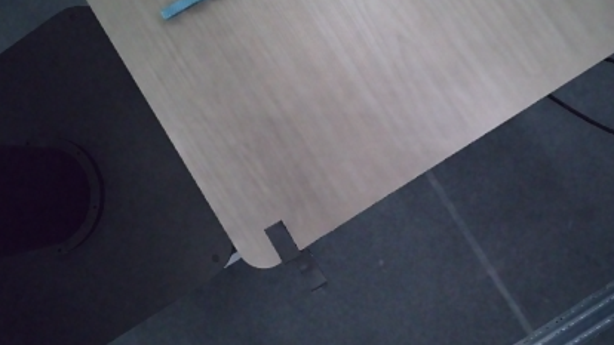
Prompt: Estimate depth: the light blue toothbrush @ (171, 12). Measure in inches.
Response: 15.4 in

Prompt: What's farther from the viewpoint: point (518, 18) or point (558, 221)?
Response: Point (558, 221)

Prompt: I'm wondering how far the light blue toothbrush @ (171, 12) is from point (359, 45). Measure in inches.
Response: 7.8 in

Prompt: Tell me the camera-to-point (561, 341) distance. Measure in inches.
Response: 35.1 in

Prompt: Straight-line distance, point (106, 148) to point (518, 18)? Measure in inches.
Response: 24.9 in

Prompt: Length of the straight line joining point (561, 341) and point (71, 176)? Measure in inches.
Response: 43.4 in

